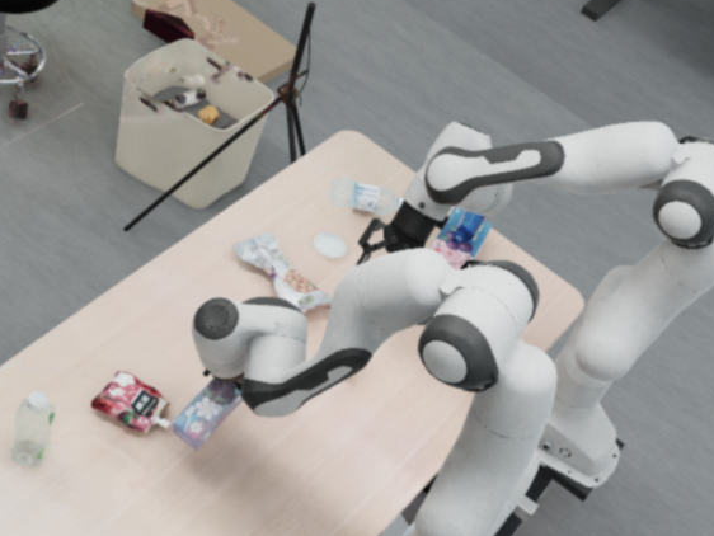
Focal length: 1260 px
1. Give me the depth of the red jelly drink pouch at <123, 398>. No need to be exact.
Depth: 2.2 metres.
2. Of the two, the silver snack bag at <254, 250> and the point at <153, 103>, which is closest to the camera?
That would be the silver snack bag at <254, 250>.
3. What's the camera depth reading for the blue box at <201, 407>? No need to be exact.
About 2.2 metres.
